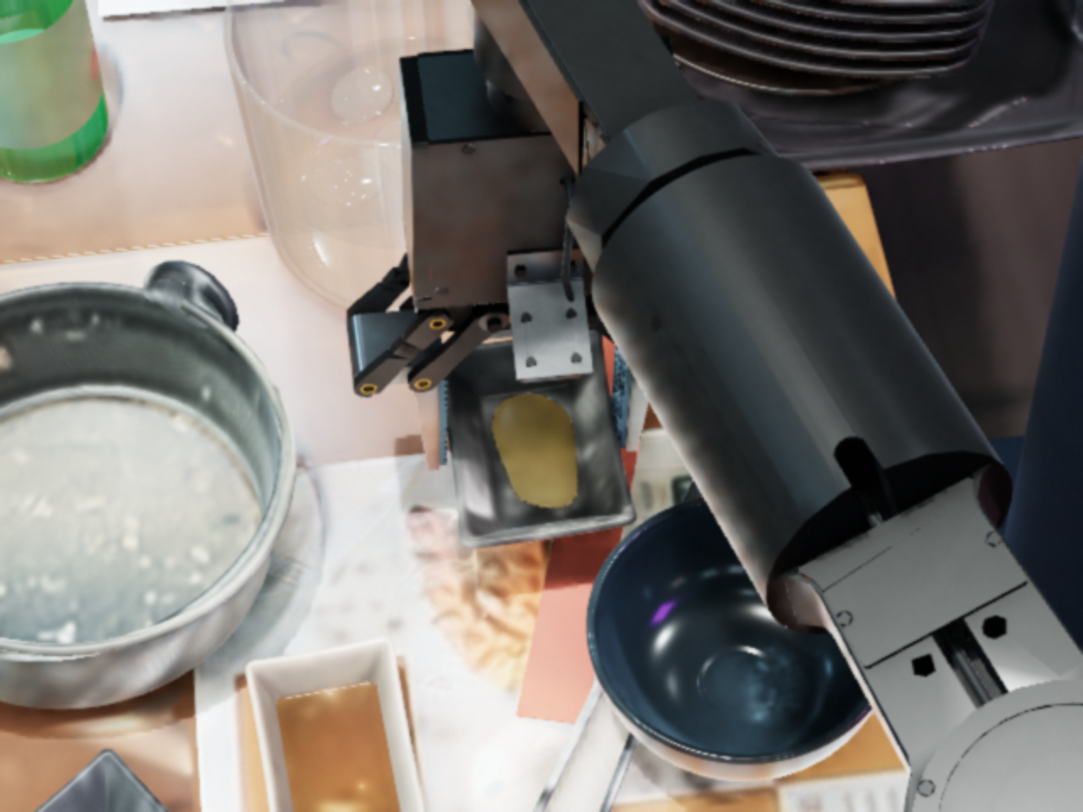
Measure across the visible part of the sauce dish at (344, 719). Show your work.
Physical size ≈ 5.5 cm
Opposite edges: (260, 750), (407, 723)
Size in the image = √((407 − 260)² + (750 − 723)²) = 149 px
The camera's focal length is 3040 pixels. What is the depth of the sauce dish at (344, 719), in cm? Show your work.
Distance from the camera = focal length × physical size / size in the image = 3040 × 5.5 / 149 = 112.2 cm
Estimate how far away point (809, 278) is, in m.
0.739
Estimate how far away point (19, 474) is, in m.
1.221
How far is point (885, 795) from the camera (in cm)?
113.5
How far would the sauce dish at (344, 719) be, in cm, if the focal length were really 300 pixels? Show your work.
Distance from the camera = focal length × physical size / size in the image = 300 × 5.5 / 149 = 11.1 cm
